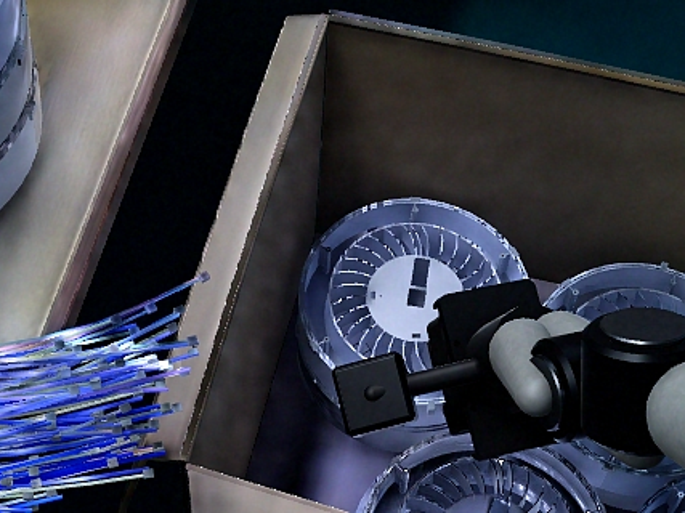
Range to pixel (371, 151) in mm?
Close to 1156 millimetres.
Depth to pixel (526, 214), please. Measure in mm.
Pixel (526, 214) sits about 1182 millimetres away.
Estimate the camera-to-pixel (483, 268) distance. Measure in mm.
Somewhere near 1165 millimetres.
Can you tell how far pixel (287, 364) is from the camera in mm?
Looks like 1205 millimetres.
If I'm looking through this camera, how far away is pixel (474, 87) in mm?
Roughly 1070 millimetres from the viewpoint.
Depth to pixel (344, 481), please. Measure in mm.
Roughly 1162 millimetres.
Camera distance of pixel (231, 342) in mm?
The camera is 958 millimetres from pixel (231, 342).
